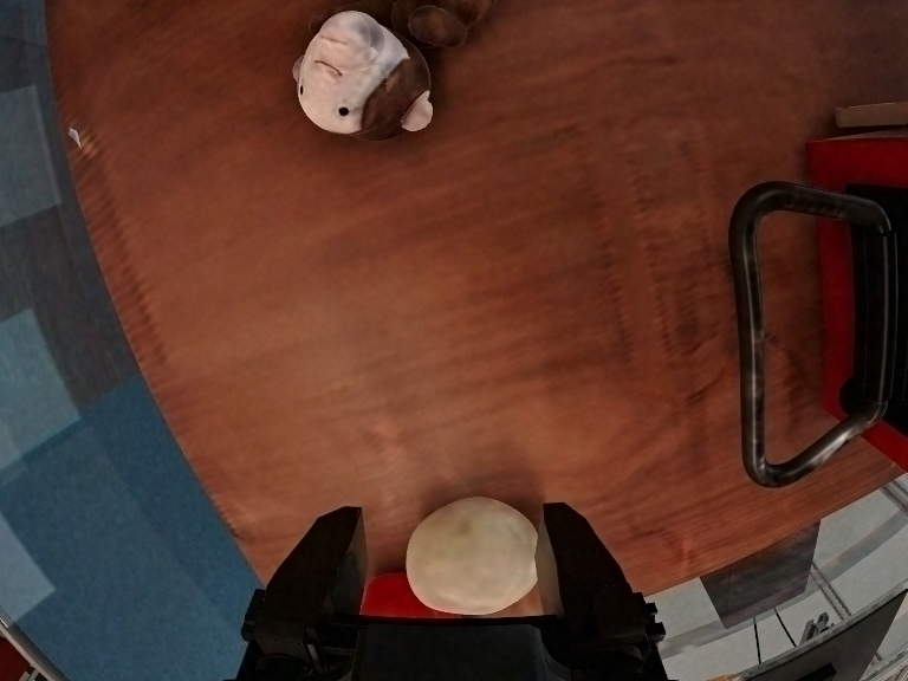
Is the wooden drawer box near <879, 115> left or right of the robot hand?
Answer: Right
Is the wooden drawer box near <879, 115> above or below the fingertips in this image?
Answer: Above
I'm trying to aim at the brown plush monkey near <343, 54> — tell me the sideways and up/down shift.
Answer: Left by 2.5 centimetres, up by 13.0 centimetres
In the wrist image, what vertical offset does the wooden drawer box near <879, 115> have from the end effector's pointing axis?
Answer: Up by 13.8 centimetres
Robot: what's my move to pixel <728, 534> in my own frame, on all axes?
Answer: Right by 13.5 centimetres, down by 5.4 centimetres, forward by 3.7 centimetres
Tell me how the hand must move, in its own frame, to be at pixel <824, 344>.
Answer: Right by 15.6 centimetres, up by 4.5 centimetres, forward by 3.8 centimetres
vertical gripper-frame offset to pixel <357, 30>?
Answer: Up by 13.6 centimetres
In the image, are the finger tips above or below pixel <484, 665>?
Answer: Above
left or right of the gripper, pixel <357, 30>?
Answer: Left
